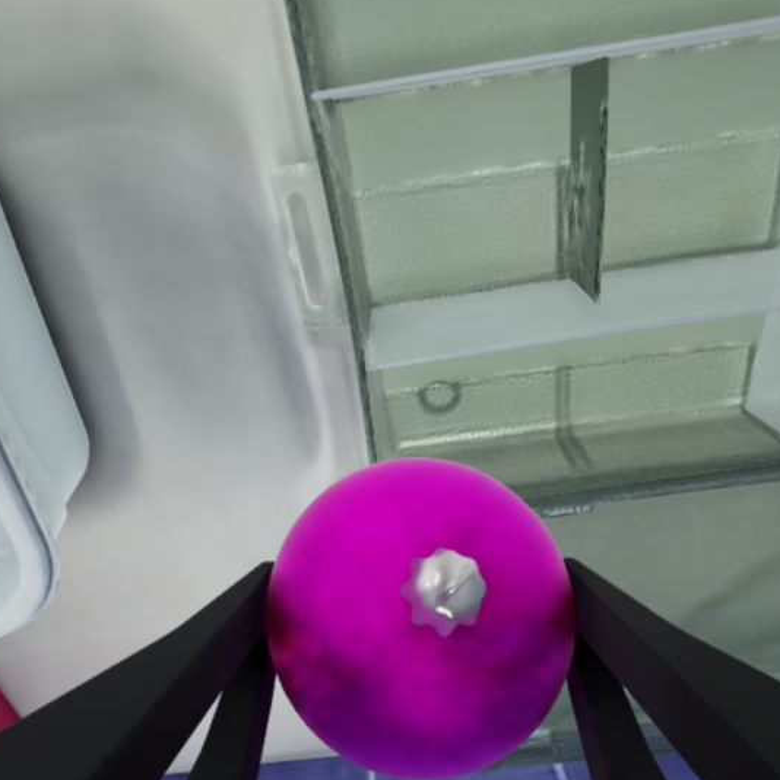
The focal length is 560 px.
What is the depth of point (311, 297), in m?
0.20
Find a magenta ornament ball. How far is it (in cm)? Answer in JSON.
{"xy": [364, 652], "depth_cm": 8.3}
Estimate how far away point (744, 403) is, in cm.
22.1
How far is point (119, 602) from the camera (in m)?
0.26
